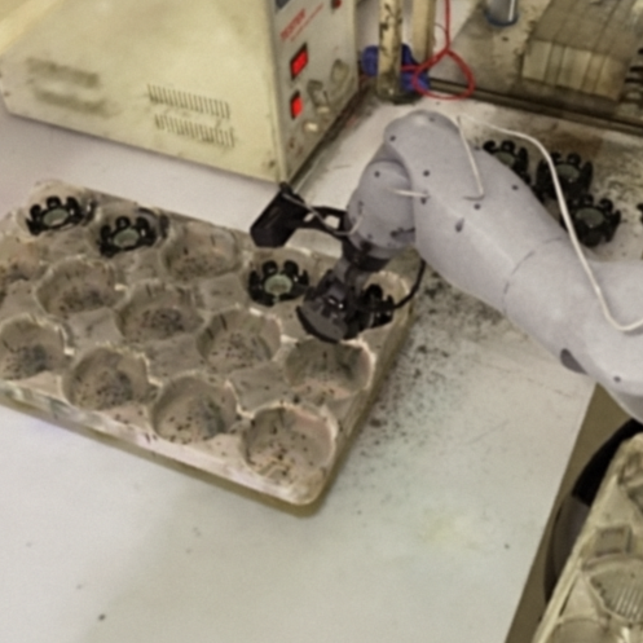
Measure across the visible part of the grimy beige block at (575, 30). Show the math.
True size: about 17.7 cm
Opposite edges: (541, 15), (637, 59)
Apparent size = sqrt((637 - 541)^2 + (59 - 15)^2) = 106 px
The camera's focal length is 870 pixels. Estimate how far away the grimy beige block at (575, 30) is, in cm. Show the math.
Distance = focal length * true size / apparent size = 870 * 17.7 / 106 = 145.3 cm
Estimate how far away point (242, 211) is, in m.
1.329
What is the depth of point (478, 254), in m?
0.708
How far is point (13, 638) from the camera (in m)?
0.926
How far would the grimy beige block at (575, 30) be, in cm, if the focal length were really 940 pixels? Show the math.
Distance = focal length * true size / apparent size = 940 * 17.7 / 106 = 157.0 cm
